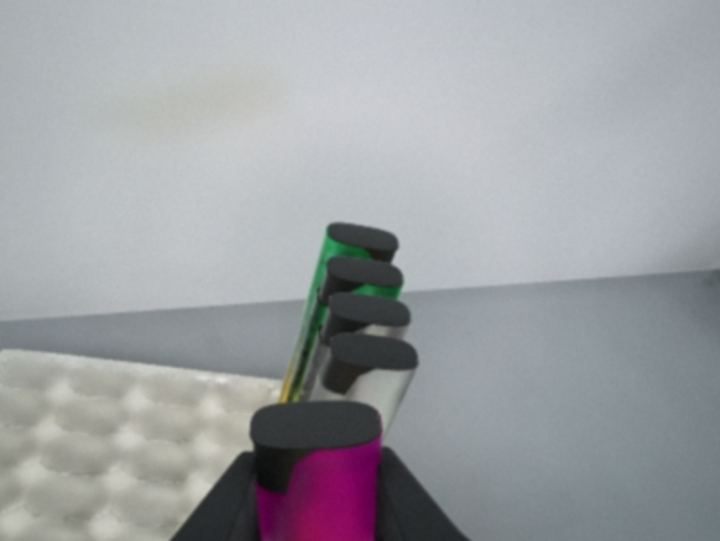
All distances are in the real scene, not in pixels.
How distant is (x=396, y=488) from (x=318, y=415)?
0.017 metres

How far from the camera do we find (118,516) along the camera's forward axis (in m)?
0.186

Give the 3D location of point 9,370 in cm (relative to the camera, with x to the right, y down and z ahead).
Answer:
(-11.3, 3.2, 21.0)

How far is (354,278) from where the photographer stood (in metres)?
0.165

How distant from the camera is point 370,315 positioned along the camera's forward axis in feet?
0.511

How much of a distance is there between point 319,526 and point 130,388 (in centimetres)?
13.1

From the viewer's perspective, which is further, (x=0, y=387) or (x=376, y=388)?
(x=0, y=387)

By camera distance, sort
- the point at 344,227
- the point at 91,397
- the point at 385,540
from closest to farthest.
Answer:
the point at 385,540
the point at 344,227
the point at 91,397

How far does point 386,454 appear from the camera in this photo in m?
0.107

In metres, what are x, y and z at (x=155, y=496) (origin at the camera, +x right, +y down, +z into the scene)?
(-0.060, 0.066, 0.191)

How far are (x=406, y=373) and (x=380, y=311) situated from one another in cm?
1.8

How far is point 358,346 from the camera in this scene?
147 mm

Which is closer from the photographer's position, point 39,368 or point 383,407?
point 383,407

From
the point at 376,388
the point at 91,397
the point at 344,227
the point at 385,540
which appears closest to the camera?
the point at 385,540

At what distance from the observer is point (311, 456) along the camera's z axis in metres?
0.099

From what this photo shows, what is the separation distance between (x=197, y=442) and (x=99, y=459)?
2.9 centimetres

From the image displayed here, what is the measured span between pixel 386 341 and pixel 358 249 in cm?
3.5

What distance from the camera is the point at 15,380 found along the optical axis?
0.211 metres

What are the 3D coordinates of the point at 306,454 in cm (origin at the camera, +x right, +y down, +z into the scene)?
(-0.8, 2.8, 9.9)

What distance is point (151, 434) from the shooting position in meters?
0.208

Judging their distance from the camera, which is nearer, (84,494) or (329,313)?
(329,313)

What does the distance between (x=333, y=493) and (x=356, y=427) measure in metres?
0.012

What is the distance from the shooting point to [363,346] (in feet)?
0.483
